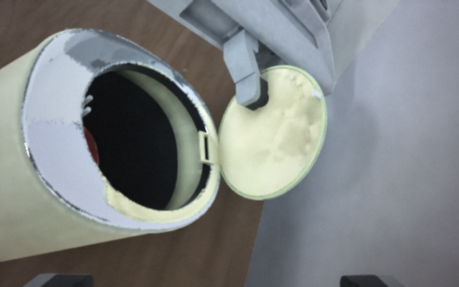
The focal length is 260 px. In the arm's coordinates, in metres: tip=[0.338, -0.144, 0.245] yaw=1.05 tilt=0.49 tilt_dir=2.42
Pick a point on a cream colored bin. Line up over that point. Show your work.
Cream colored bin: at (171, 185)
Spot straight below the gripper: (200, 278)
Gap right in the image ≈ -0.028 m
Gap up in the image ≈ 0.065 m
Image right, in the arm's axes = (cos(yaw), sin(yaw)) = (cos(1.05), sin(1.05)) = (0.498, 0.867)
Image up, in the arm's axes = (-sin(yaw), cos(yaw)) = (-0.867, 0.498)
Move = gap right × image right + gap up × image up = -0.028 × (0.498, 0.867) + 0.065 × (-0.867, 0.498) = (-0.070, 0.008) m
Goal = tip + move = (0.338, -0.144) + (-0.070, 0.008) = (0.268, -0.136) m
Length of the move = √((-0.070)² + 0.008²) = 0.070 m
Lined up before moving (within 0.02 m)? 0.070 ≥ 0.02, so no
